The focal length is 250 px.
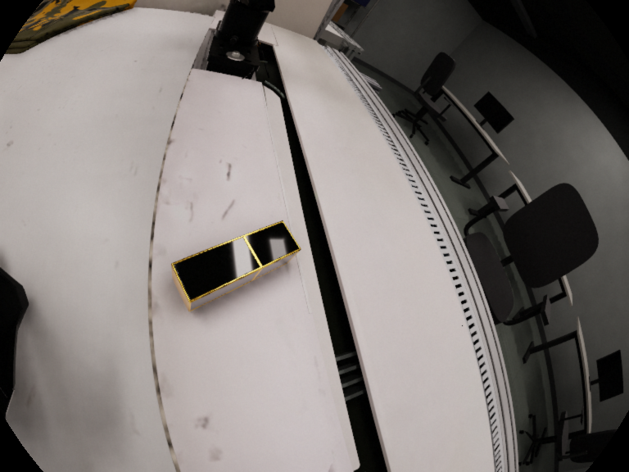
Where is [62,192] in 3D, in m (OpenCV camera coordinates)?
(-0.171, -0.029, 0.104)

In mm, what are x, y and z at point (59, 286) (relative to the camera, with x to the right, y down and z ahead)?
(-144, 28, 84)

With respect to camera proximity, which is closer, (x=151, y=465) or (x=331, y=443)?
(x=151, y=465)

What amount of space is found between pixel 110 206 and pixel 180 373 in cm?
11.1

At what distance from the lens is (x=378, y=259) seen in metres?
0.215

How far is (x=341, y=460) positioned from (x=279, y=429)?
0.163 feet

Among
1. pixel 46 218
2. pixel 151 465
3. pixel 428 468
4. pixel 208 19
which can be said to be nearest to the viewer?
pixel 151 465

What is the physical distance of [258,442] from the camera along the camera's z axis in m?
0.100

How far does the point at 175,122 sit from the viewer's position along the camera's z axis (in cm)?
17.8

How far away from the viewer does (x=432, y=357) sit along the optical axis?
189 millimetres

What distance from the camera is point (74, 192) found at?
0.109 meters

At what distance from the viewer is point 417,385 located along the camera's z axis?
0.549 ft

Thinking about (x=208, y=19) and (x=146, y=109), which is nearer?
(x=146, y=109)

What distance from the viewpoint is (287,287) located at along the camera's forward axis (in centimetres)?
15.9

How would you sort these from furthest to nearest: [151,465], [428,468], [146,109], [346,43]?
1. [346,43]
2. [146,109]
3. [428,468]
4. [151,465]

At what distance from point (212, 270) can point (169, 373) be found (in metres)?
0.061

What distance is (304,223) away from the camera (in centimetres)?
20.4

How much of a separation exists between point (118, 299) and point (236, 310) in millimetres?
70

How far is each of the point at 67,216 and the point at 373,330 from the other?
0.231 m

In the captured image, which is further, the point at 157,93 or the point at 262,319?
the point at 157,93

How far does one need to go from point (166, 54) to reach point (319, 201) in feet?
0.944

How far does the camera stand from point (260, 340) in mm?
133

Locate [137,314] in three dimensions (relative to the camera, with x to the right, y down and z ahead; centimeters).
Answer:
(-9.6, 4.2, 10.6)
